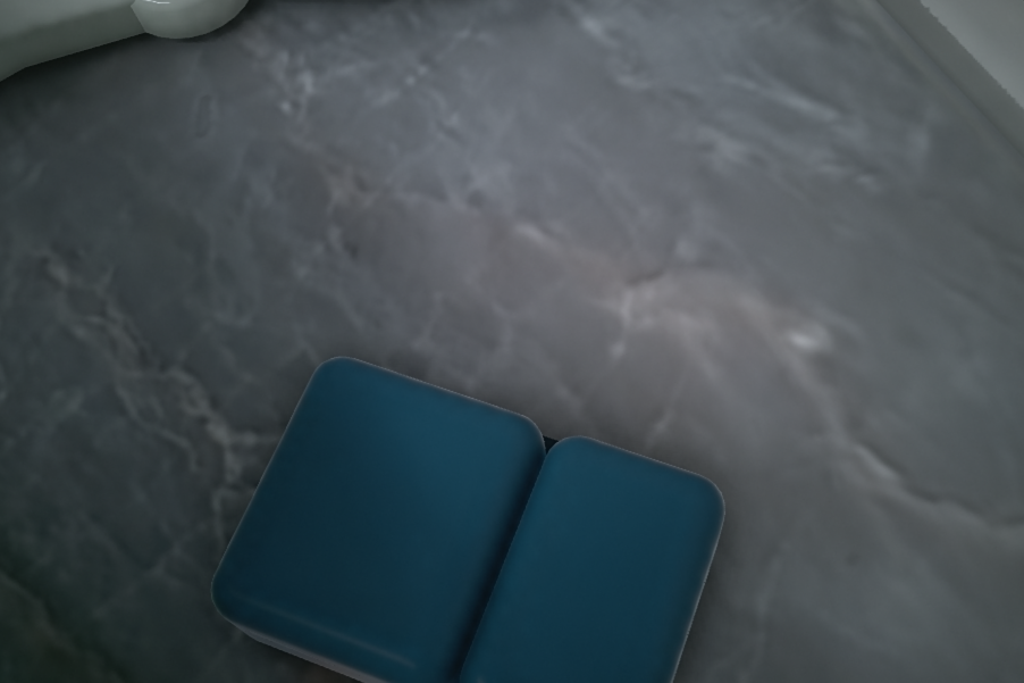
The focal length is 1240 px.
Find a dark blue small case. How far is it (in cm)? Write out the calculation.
Pixel: (421, 494)
Edge pixels: (257, 486), (689, 631)
Span in pixels = √((689 - 257)² + (631 - 486)²) = 456 px
Real span ≈ 6.2 cm
Depth = focal length × real span / span in pixels = 1240 × 6.2 / 456 = 16.9 cm
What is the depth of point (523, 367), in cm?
20.3
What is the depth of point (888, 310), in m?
0.206
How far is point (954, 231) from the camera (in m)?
0.212
